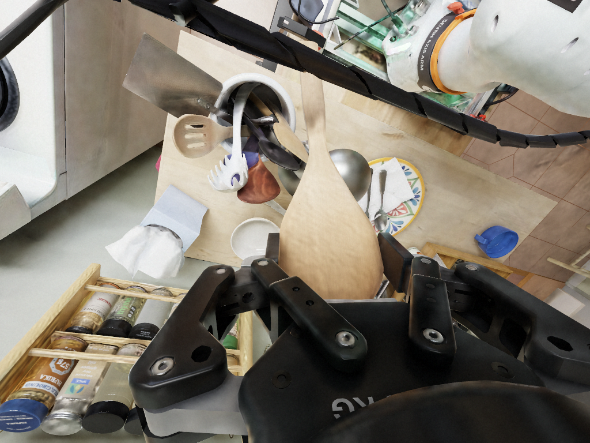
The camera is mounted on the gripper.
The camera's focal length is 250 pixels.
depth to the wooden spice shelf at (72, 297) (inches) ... 16.4
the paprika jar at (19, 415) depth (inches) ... 11.7
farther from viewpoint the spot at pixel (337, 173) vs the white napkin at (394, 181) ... white napkin at (394, 181)
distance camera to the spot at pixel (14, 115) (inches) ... 20.2
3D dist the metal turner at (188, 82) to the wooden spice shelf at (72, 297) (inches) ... 15.6
